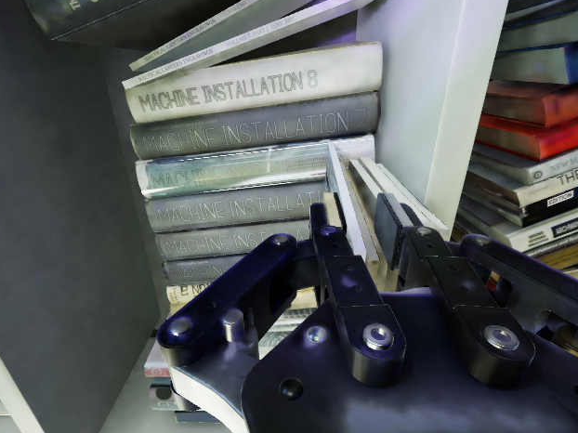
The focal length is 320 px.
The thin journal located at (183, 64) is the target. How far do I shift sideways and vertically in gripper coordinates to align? left by 12.6 centimetres, then up by 6.3 centimetres
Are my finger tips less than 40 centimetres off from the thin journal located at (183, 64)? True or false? true
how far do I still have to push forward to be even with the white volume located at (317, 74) around 18.7 centimetres
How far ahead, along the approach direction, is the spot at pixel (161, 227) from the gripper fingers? around 17.8 centimetres
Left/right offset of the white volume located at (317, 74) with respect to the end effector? left by 1.1 centimetres
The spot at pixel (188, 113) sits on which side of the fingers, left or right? left
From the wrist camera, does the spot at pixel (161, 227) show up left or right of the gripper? left
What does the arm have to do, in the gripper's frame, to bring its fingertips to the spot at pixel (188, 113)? left by 14.1 centimetres, then up by 1.6 centimetres, then forward by 19.0 centimetres
